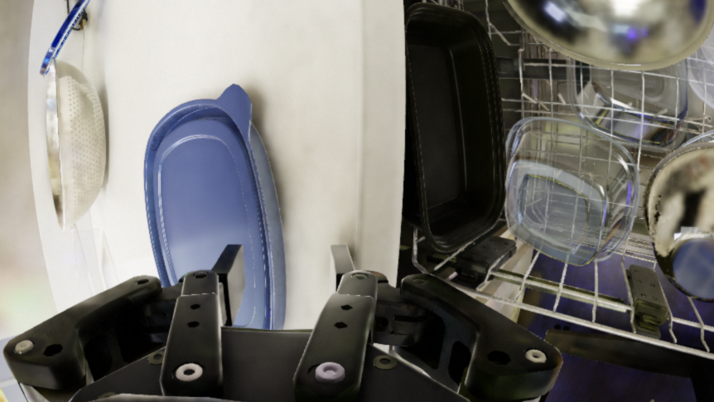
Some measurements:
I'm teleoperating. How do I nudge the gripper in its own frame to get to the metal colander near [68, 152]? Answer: left by 278 mm / up by 56 mm / forward by 214 mm
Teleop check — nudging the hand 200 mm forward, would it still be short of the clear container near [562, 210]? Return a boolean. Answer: false
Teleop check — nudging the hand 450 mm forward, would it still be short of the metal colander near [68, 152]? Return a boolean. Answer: false
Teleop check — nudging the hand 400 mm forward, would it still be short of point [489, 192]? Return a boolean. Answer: false
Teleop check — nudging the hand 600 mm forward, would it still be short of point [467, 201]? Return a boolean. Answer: false
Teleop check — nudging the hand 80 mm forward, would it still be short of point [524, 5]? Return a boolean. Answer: true
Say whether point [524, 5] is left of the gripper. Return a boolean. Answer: false
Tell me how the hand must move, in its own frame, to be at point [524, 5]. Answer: right by 228 mm / up by 208 mm / forward by 158 mm
